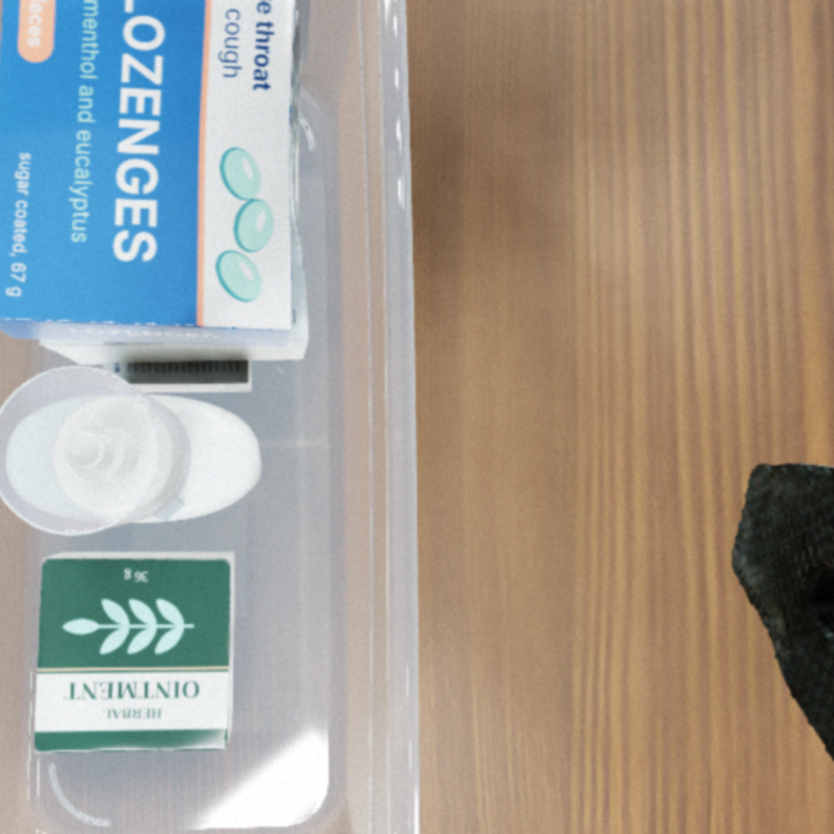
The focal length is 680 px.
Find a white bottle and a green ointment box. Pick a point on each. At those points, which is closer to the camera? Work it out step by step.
White bottle: pixel (222, 453), depth: about 16.5 cm
Green ointment box: pixel (119, 653), depth: about 22.9 cm
Compare the depths: 16.5 < 22.9
Answer: white bottle
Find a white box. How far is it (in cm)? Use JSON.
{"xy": [201, 377], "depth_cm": 23.8}
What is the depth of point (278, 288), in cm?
18.2
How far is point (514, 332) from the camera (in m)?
0.273
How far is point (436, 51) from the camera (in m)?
0.282
